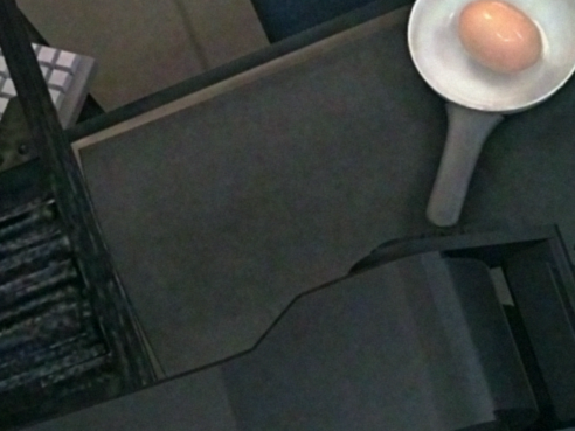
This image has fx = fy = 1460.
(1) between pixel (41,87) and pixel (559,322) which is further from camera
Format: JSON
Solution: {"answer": "pixel (41,87)"}
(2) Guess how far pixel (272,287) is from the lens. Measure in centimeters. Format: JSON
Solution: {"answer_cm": 96.1}
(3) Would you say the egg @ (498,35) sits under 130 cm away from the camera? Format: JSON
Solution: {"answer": true}
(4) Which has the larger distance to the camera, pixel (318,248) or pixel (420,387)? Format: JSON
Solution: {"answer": "pixel (318,248)"}
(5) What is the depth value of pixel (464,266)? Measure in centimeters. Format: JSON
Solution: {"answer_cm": 47.0}
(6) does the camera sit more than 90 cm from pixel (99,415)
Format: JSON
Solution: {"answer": false}
